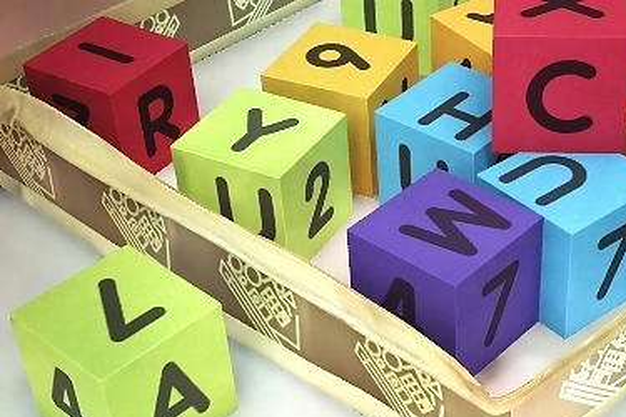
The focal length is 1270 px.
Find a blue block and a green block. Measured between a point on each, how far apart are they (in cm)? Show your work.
Blue block: at (623, 246), depth ≈ 47.2 cm
Green block: at (116, 347), depth ≈ 40.8 cm
Difference across the image ≈ 17.6 cm
Depth difference = 47.2 - 40.8 = 6.4 cm
Straight-line distance = √(difference across the image² + depth difference²) = √(17.6² + 6.4²) = 18.7 cm
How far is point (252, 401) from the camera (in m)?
0.459
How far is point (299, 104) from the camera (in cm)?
51.3
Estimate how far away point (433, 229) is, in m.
0.447
